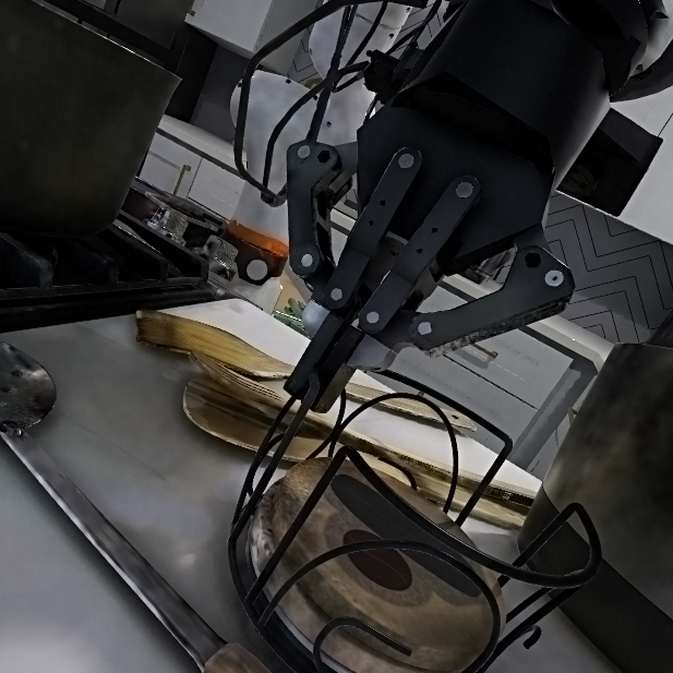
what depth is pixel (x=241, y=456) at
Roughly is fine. 12 inches
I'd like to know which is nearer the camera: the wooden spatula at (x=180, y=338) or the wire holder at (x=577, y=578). the wire holder
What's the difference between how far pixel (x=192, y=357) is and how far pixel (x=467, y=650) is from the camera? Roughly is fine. 6 inches
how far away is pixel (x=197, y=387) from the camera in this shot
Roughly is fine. 13 inches
